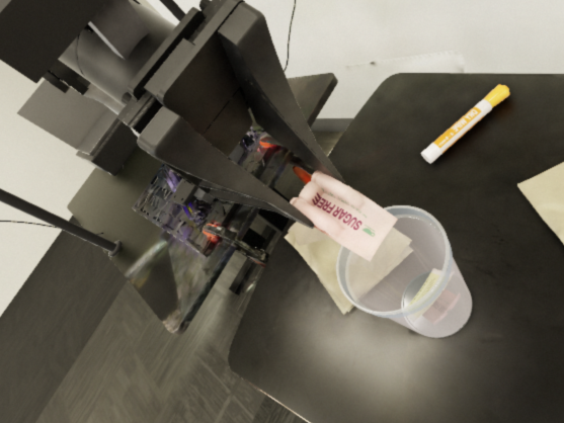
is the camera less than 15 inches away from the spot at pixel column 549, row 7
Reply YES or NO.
NO
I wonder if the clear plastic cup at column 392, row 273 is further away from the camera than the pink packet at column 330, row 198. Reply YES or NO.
YES
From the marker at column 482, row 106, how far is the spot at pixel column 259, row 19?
13.8 inches
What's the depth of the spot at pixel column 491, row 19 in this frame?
41.9 inches
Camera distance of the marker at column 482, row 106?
16.0 inches
